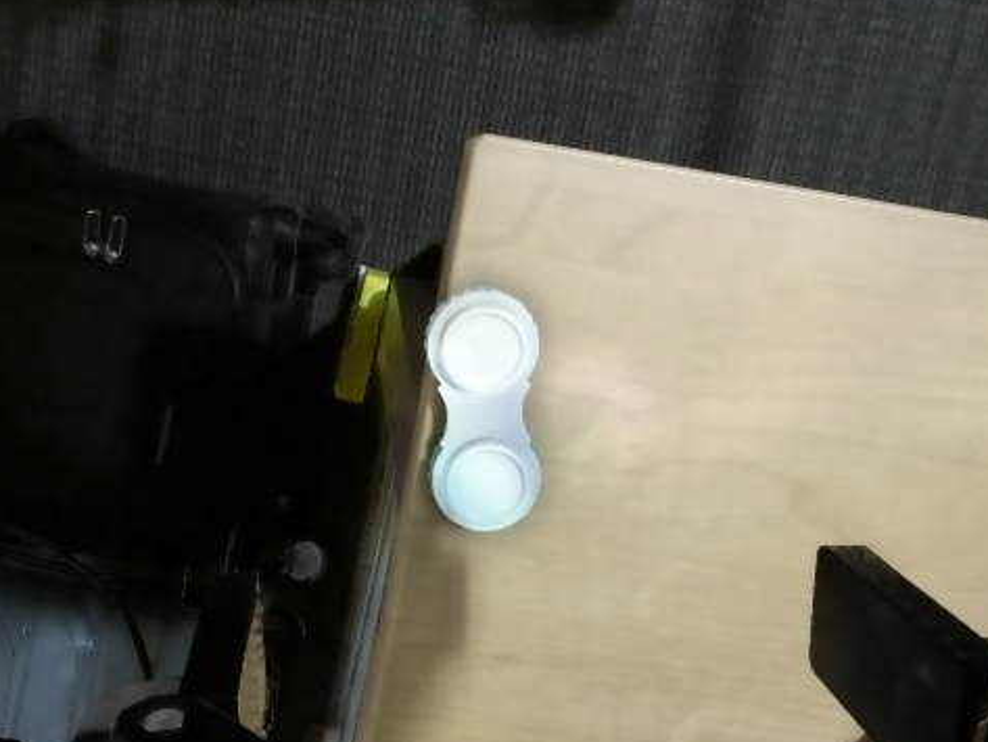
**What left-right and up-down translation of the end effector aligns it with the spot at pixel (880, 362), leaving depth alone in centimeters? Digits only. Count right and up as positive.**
[12.6, 1.0]

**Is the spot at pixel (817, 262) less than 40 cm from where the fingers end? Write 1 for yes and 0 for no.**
1

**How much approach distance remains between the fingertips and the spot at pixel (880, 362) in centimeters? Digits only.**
11.7

